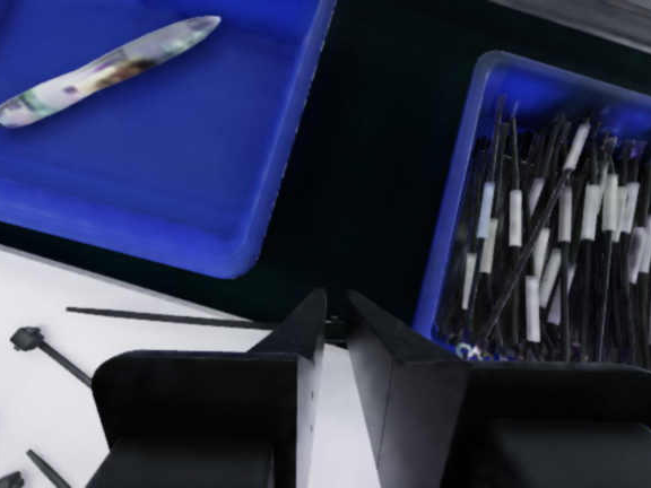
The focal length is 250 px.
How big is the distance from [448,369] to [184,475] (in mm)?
39

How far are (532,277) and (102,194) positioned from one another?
23.2cm

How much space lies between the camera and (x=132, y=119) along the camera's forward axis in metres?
0.148

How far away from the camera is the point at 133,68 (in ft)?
0.475

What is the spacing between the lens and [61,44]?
0.494ft

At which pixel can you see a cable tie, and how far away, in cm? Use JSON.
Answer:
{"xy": [115, 313], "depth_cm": 10.0}

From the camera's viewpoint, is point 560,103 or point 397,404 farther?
point 560,103

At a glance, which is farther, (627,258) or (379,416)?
(627,258)

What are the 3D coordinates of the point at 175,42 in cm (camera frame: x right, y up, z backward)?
(-9.1, 12.1, -14.7)

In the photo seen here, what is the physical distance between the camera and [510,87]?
15.4 cm

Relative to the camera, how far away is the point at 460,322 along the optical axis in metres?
0.125

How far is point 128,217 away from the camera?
0.444ft

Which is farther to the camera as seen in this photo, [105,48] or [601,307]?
[105,48]

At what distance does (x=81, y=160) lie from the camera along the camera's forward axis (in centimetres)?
14.1

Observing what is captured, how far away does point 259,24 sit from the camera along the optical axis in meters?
0.162

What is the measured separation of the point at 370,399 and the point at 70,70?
0.241 metres

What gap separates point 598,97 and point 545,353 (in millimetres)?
142

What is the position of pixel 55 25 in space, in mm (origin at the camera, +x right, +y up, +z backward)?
(-174, 140, -152)
